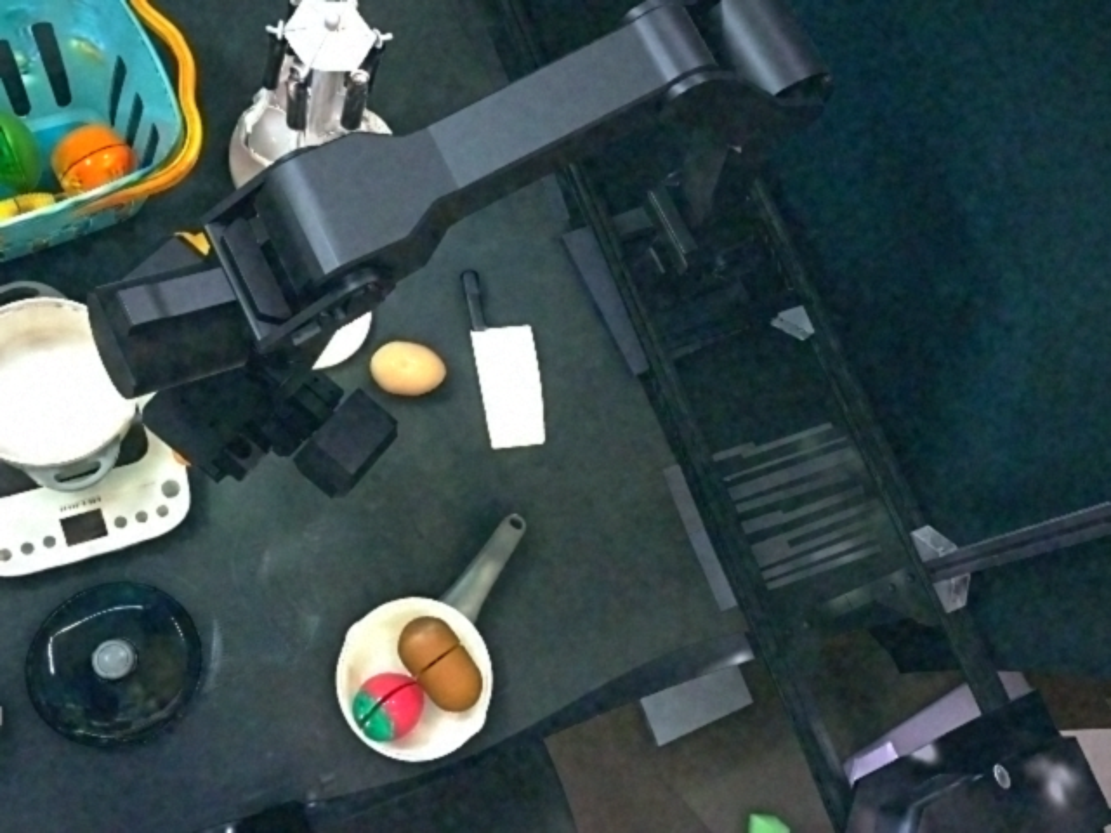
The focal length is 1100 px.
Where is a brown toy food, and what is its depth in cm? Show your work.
Pixel: (447, 682)
Edges: (438, 661), (472, 706)
Size in the image = √((472 - 438)² + (706 - 661)²) = 56 px
Actual size ≈ 4.3 cm
Depth = focal length · actual size / size in the image = 1100 · 4.3 / 56 = 84.5 cm
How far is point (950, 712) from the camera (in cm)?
113.9
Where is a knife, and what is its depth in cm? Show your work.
Pixel: (516, 394)
Edges: (475, 362), (534, 350)
Size in the image = √((534 - 475)² + (362 - 350)²) = 60 px
Actual size ≈ 5.2 cm
Depth = focal length · actual size / size in the image = 1100 · 5.2 / 60 = 95.3 cm
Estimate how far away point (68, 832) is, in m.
0.742
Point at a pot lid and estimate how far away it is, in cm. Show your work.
Pixel: (153, 658)
Edges: (56, 607), (172, 723)
Size in the image = √((172 - 56)² + (723 - 607)²) = 164 px
Actual size ≈ 11.5 cm
Depth = focal length · actual size / size in the image = 1100 · 11.5 / 164 = 77.1 cm
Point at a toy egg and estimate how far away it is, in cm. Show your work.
Pixel: (391, 368)
Edges: (371, 368), (443, 368)
Size in the image = 443 - 371 = 72 px
Actual size ≈ 5.7 cm
Depth = focal length · actual size / size in the image = 1100 · 5.7 / 72 = 87.1 cm
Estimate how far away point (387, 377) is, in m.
0.862
